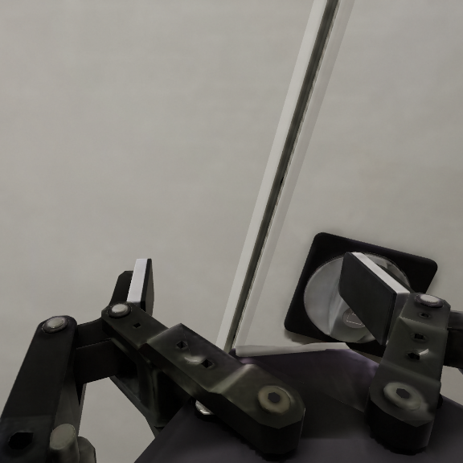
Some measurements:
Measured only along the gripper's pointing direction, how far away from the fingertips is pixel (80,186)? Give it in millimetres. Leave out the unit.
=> 128
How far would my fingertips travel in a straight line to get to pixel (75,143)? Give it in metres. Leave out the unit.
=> 0.175
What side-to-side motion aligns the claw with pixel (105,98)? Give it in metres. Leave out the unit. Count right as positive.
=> -0.083
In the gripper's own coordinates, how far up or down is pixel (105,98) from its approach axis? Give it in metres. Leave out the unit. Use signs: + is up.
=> 0.073
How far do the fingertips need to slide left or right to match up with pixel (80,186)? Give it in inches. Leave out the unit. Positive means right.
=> -4.3
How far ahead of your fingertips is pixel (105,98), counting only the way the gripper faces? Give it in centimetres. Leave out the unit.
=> 12.7
